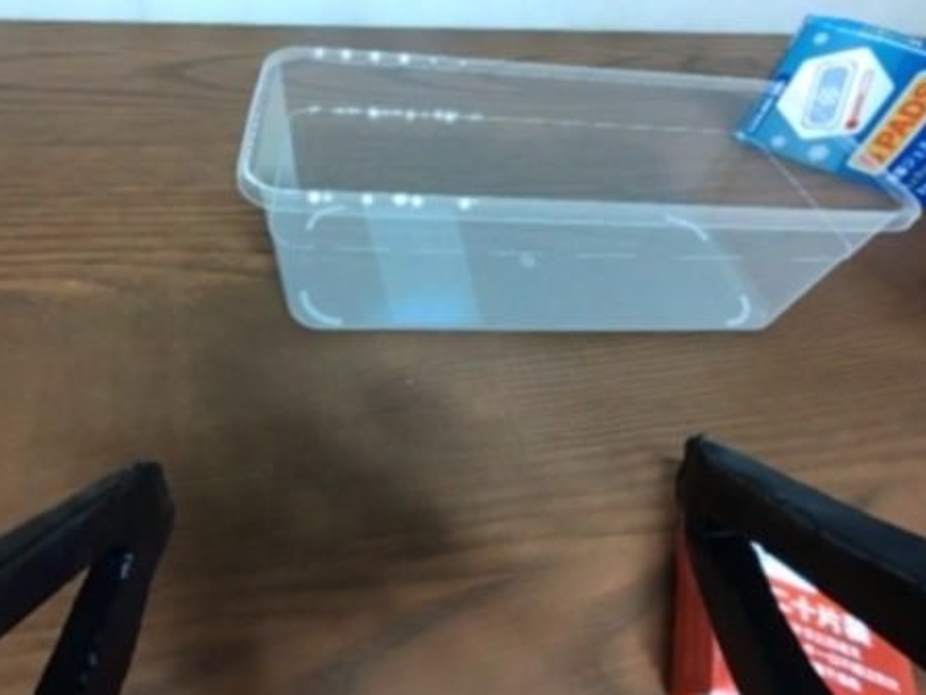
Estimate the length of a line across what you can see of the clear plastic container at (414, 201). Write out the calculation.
Actual span ~ 15.5 cm
Opposite edges: (577, 330), (581, 66)
Span in the image = sqrt((581 - 577)**2 + (330 - 66)**2) = 264 px
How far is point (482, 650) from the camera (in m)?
0.194
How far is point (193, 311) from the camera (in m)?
0.282
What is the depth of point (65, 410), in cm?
23.7
